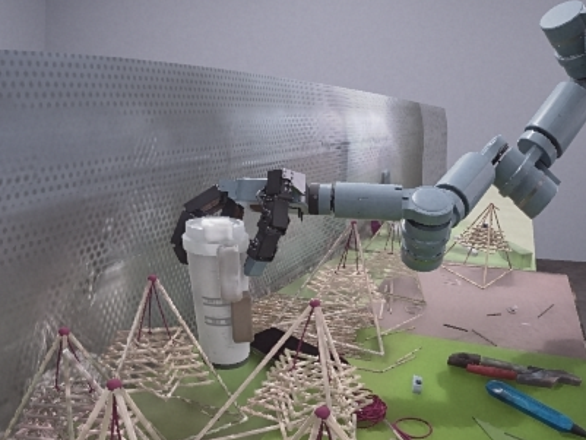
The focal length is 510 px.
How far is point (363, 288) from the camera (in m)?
0.776
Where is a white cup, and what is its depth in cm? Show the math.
Location: (231, 312)
Opposite edges: (195, 311), (251, 303)
Apparent span = √((251 - 195)² + (311 - 303)²) = 57 px
True span ≈ 7.3 cm
Depth = focal length · true span / apparent span = 510 · 7.3 / 57 = 65.3 cm
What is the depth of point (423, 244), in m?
0.650
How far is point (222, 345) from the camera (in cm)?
64.0
